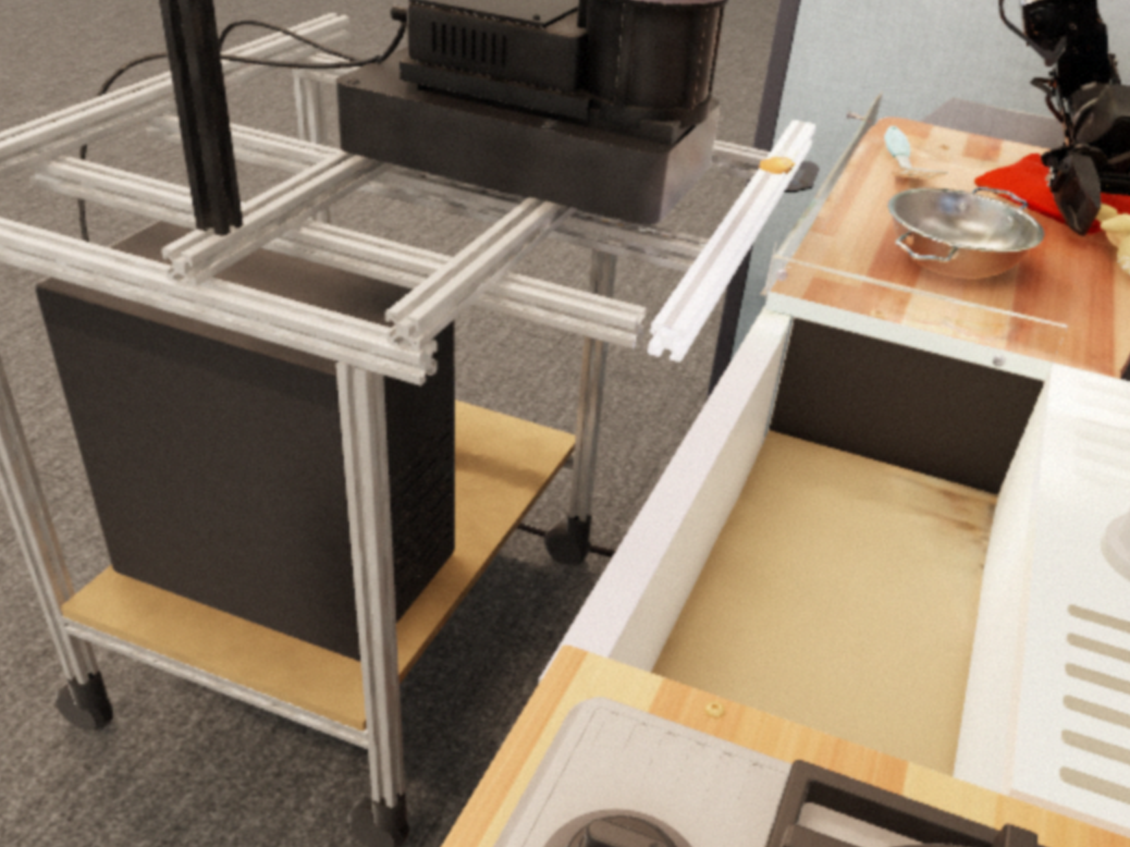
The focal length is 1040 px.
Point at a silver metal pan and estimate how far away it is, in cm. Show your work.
Position in the image: (988, 245)
Opposite edges: (895, 235), (1042, 231)
Apparent span = √((1042 - 895)² + (235 - 231)²) = 147 px
Physical span ≈ 9.0 cm
Depth = focal length × physical span / apparent span = 1040 × 9.0 / 147 = 63.7 cm
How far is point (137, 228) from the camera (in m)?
1.763
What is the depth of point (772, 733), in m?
0.354
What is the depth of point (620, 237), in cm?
71.8
